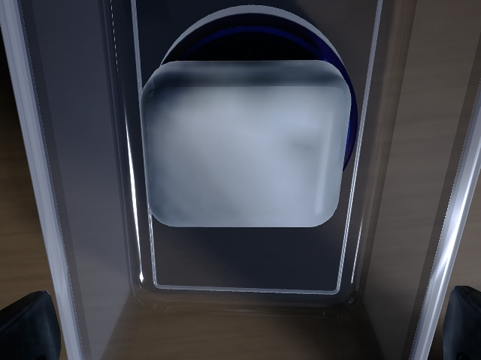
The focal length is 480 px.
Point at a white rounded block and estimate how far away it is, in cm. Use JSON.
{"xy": [270, 166], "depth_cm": 14.8}
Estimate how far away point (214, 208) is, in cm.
15.5
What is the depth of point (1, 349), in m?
0.074
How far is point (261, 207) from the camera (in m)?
0.155
